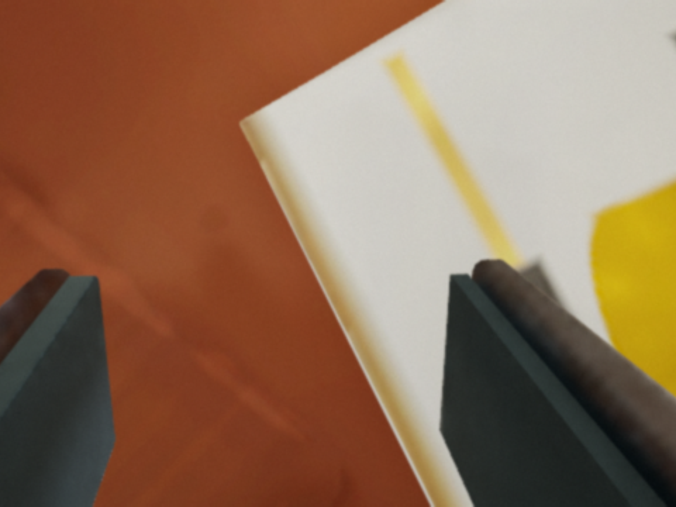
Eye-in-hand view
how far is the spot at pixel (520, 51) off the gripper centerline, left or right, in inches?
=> right by 1.6 in
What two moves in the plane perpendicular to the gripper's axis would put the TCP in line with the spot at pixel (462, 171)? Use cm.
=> right by 3.1 cm; up by 1.5 cm
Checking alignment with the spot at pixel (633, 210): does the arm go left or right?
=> right
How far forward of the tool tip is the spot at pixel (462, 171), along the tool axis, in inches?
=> 1.4 in
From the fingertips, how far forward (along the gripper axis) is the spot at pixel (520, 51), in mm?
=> 41 mm
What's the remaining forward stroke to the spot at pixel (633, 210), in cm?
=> 2.8 cm
